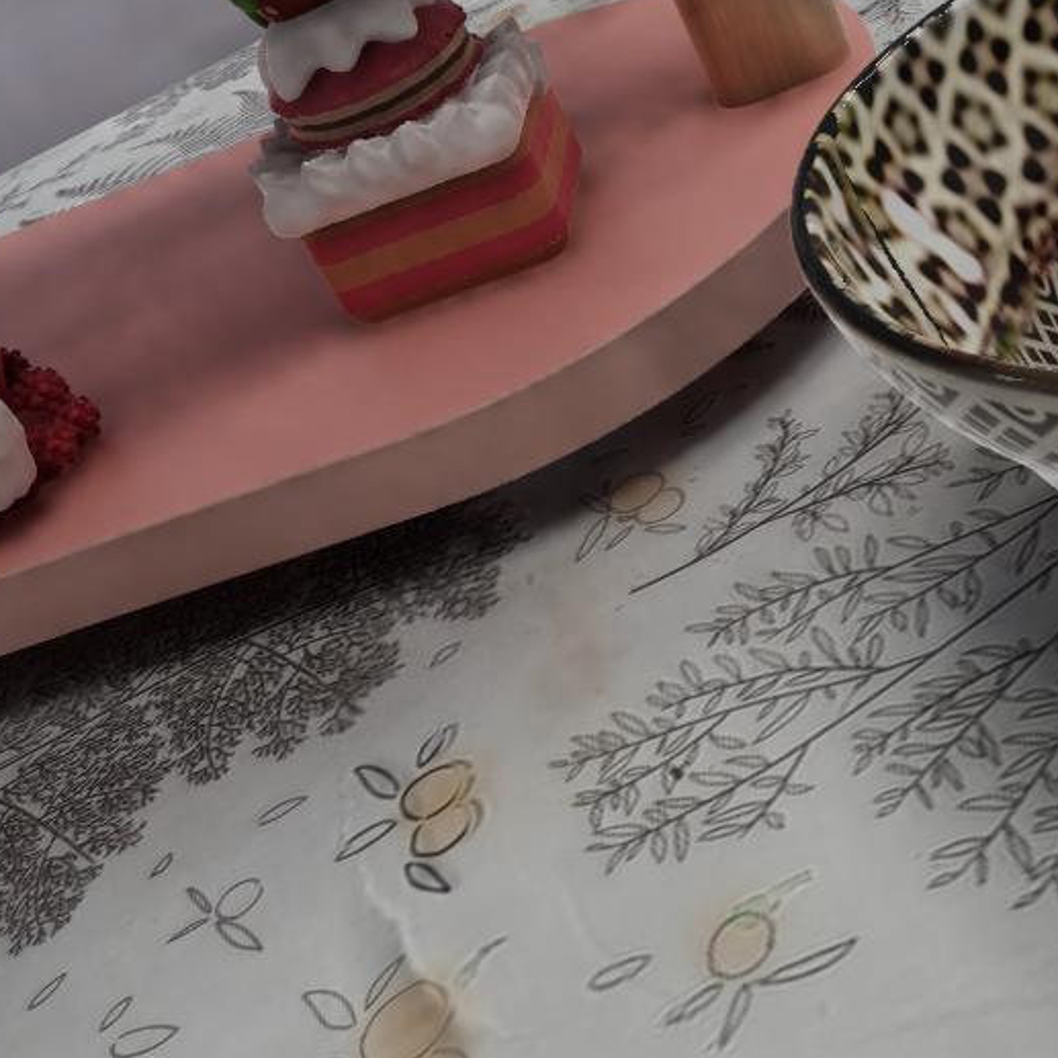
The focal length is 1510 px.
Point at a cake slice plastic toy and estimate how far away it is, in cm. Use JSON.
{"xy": [414, 76], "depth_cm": 26.1}
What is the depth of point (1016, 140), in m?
0.22
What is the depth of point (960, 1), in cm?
22.0
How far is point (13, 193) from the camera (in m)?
0.57
